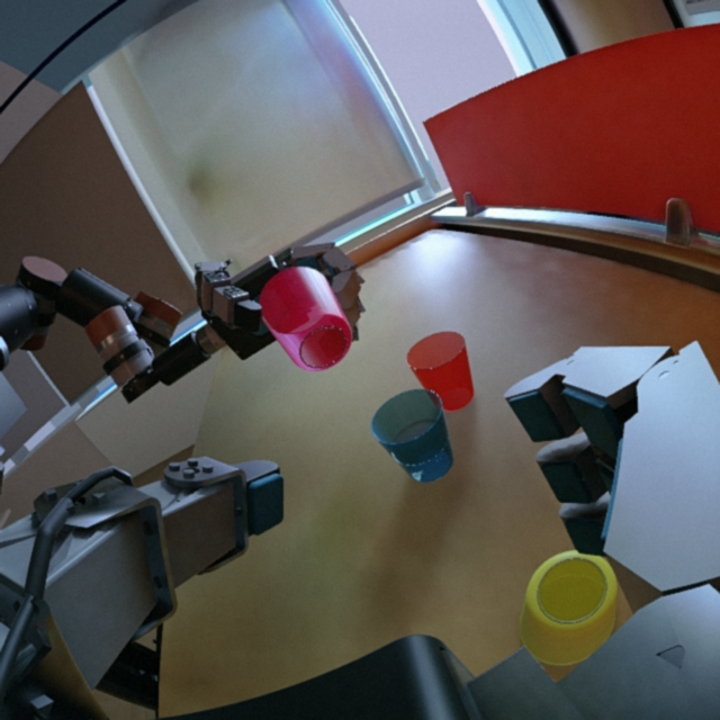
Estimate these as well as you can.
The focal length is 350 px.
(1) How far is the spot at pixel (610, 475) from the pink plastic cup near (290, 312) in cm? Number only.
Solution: 25.5
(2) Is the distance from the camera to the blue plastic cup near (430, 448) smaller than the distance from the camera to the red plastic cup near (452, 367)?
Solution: yes
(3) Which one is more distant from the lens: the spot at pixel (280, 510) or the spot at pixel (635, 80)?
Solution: spot at pixel (635, 80)
